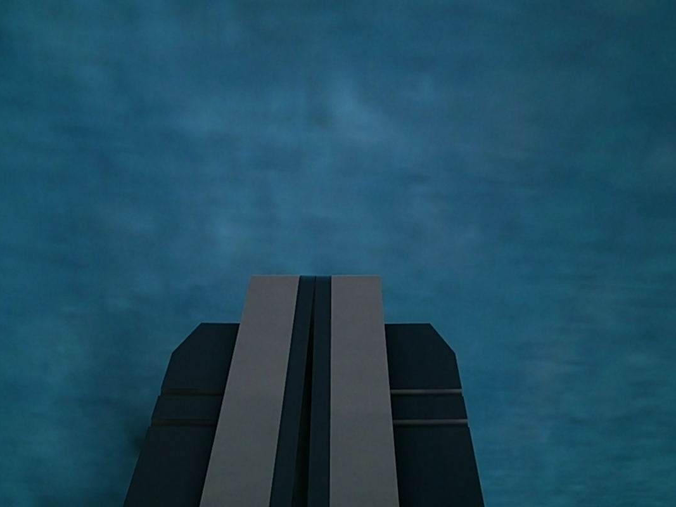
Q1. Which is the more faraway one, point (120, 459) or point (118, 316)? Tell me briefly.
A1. The more distant is point (120, 459).

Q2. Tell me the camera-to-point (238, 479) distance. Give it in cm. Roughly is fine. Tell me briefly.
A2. Roughly 6 cm.

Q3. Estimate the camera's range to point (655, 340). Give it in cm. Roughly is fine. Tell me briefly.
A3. 18 cm, roughly.

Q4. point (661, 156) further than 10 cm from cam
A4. Yes

